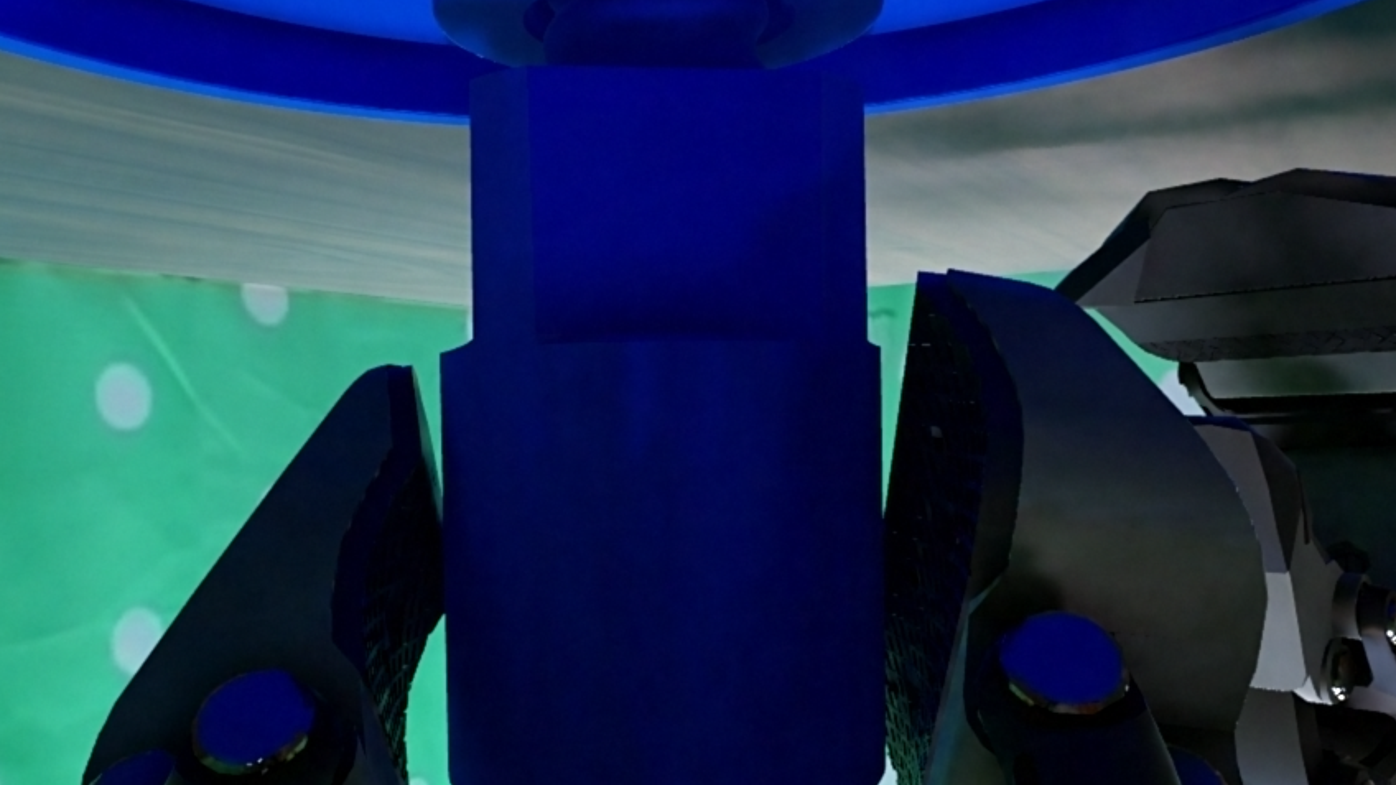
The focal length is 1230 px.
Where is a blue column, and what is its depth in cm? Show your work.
Position in the image: (656, 308)
Edge pixels: (441, 408), (882, 402)
Size in the image = sqrt((882 - 441)^2 + (408 - 402)^2) = 441 px
Actual size: about 4.0 cm
Depth = focal length * actual size / size in the image = 1230 * 4.0 / 441 = 11.2 cm
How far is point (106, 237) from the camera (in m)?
0.433
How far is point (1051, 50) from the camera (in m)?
0.192
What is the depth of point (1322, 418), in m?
0.225
